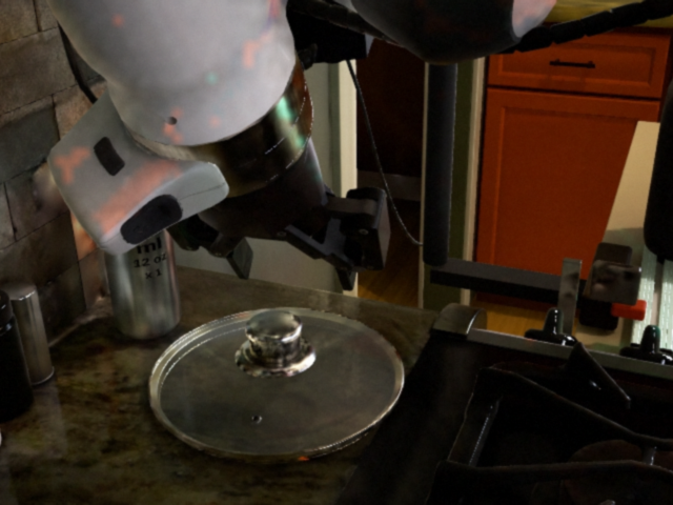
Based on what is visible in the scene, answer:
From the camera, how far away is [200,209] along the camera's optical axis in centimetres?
39.7

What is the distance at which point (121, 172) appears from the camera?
0.383 metres

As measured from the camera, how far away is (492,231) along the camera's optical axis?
236.0 cm

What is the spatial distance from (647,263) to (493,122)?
133.9 centimetres

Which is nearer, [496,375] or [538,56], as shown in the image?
[496,375]

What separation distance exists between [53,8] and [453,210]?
201.6cm

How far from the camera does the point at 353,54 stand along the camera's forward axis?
1.463ft

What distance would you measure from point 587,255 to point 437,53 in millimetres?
2073

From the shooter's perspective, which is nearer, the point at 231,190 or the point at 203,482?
the point at 231,190

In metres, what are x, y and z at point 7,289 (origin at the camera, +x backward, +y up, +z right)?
(-0.619, -0.028, -0.247)

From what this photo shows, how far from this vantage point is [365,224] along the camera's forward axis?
18.33 inches

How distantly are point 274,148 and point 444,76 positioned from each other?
0.572 metres

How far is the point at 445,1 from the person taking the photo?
0.292 meters

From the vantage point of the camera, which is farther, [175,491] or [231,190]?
[175,491]

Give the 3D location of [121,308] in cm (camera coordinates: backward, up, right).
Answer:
(-68.2, -4.7, -17.8)

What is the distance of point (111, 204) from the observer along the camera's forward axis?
14.96 inches

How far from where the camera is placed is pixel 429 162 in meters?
0.967
